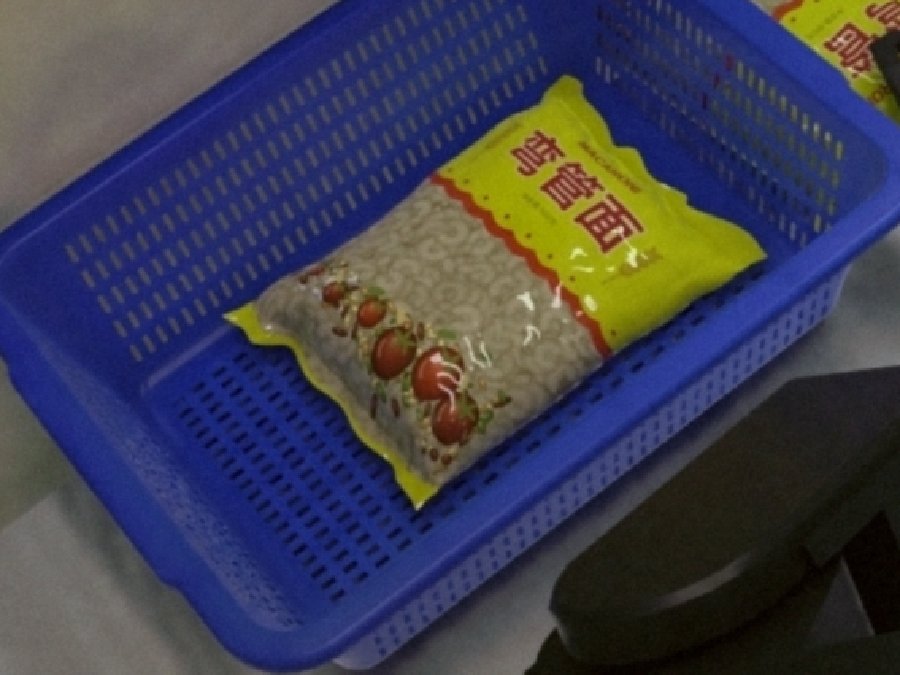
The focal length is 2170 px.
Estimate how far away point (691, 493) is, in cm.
69.5
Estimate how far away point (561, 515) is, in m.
0.923
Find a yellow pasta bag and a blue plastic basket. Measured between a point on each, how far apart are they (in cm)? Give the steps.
Yellow pasta bag: pixel (413, 321), depth ≈ 96.4 cm
Blue plastic basket: pixel (880, 178), depth ≈ 90.3 cm
Offset across the image ≈ 20.6 cm
Depth offset = 96.4 − 90.3 = 6.1 cm
Total distance = √(offset across the image² + depth offset²) = √(20.6² + 6.1²) = 21.5 cm
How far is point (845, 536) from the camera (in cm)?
64.8
